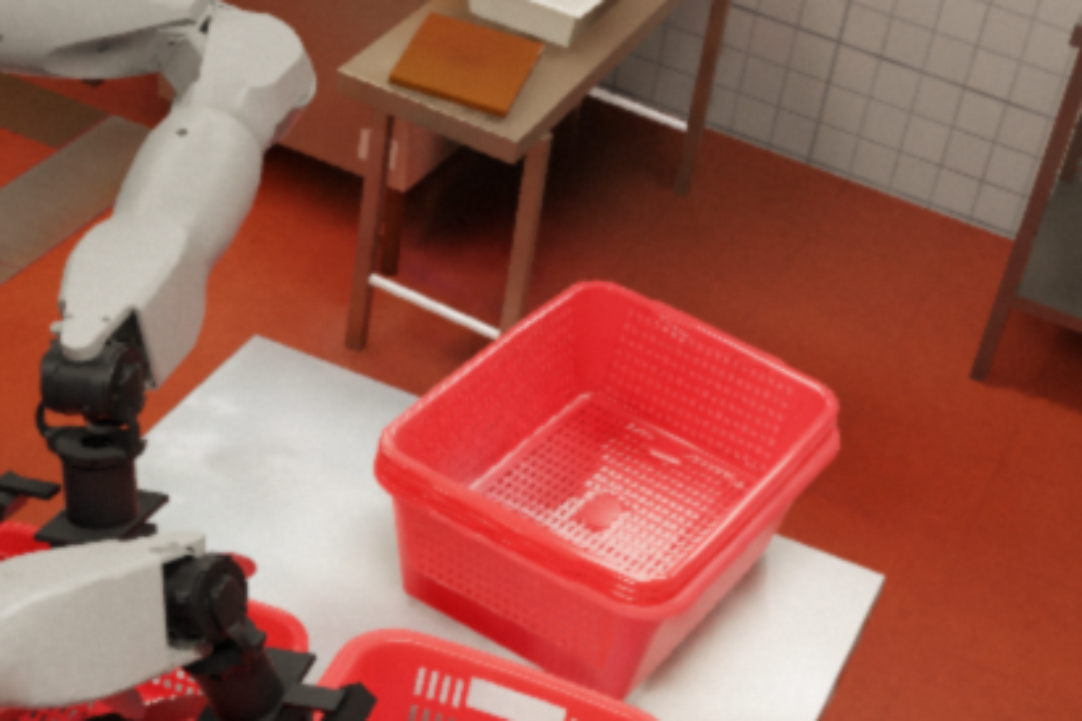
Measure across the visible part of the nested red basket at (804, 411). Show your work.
True span ≈ 34.0 cm
Edges: (474, 356), (755, 504)
Span in pixels = √((755 − 474)² + (504 − 356)²) = 318 px
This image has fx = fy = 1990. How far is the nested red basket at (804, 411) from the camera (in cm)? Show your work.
Depth = focal length × true span / span in pixels = 1990 × 34.0 / 318 = 212.8 cm
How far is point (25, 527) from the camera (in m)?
1.844
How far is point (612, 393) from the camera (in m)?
2.249
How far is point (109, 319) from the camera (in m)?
1.557
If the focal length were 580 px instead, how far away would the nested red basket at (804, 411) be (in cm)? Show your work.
Depth = focal length × true span / span in pixels = 580 × 34.0 / 318 = 62.0 cm
